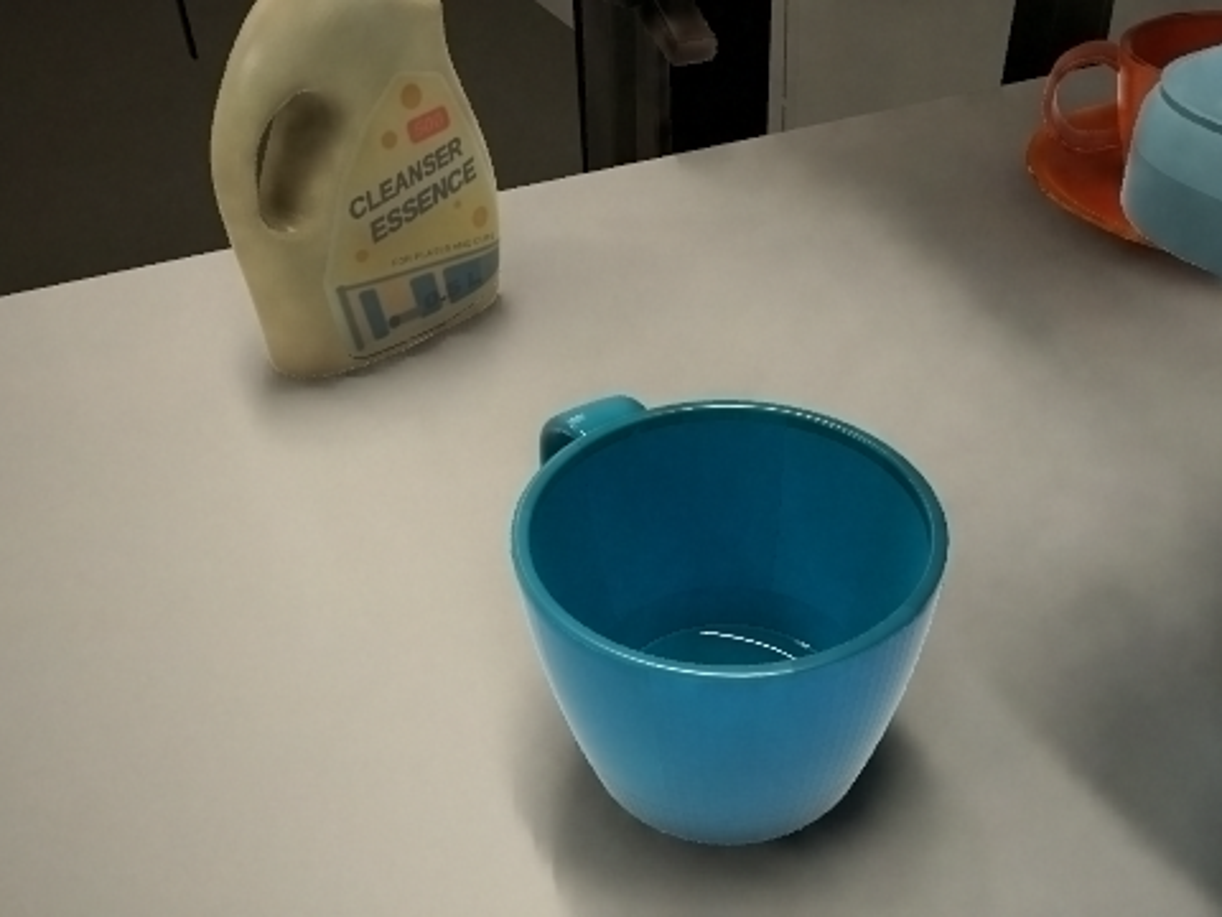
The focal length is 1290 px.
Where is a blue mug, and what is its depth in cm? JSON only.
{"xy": [737, 617], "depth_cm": 21.2}
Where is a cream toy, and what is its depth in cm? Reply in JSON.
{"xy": [411, 243], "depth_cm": 27.5}
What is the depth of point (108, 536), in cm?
23.6
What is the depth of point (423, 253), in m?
0.279
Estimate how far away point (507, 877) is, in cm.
17.8
